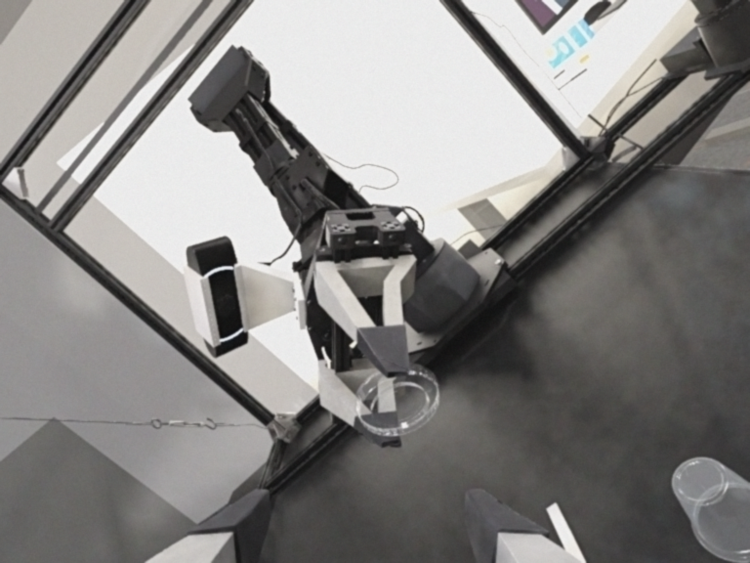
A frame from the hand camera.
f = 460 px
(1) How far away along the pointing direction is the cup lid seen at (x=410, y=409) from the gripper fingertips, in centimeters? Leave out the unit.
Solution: 9.9
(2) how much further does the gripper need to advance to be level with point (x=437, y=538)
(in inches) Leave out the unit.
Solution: 7.8
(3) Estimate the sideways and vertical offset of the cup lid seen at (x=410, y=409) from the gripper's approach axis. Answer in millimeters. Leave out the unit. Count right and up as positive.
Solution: 22, -32
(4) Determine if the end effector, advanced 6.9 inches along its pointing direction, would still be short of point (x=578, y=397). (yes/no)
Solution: yes
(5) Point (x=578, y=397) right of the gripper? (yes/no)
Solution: yes
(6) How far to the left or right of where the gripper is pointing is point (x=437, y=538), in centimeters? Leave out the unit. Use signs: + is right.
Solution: 5.6
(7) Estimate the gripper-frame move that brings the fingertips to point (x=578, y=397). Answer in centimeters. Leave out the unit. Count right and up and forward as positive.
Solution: 17.6, -10.3, 23.0
